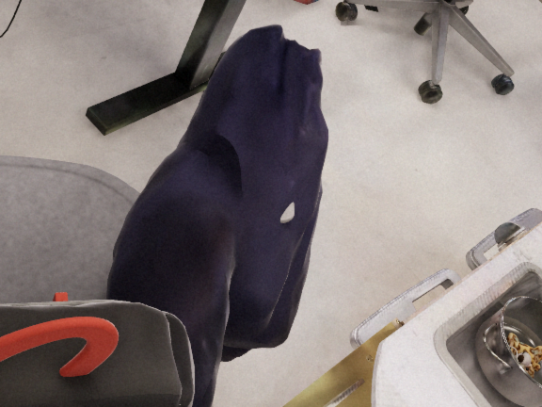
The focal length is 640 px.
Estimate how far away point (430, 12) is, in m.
2.116
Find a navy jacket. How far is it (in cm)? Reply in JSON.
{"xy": [273, 155], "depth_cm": 69.7}
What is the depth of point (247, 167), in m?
0.677
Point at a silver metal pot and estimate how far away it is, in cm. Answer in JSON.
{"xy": [527, 320], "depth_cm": 83.7}
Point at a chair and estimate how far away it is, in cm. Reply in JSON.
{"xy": [433, 14], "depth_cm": 210.4}
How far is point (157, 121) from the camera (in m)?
1.512
